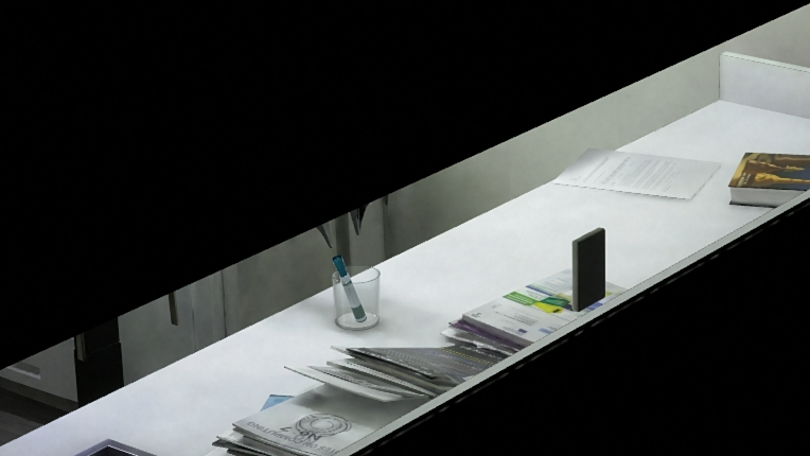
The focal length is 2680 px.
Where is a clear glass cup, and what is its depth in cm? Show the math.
Pixel: (365, 294)
Edge pixels: (334, 297), (380, 297)
Span in pixels = 380 - 334 = 46 px
Real span ≈ 7.8 cm
Distance = focal length * real span / span in pixels = 2680 * 7.8 / 46 = 454.4 cm
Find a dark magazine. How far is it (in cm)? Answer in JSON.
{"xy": [437, 360], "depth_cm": 423.3}
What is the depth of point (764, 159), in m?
5.186
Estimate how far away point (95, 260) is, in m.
3.311
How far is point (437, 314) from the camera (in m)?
4.582
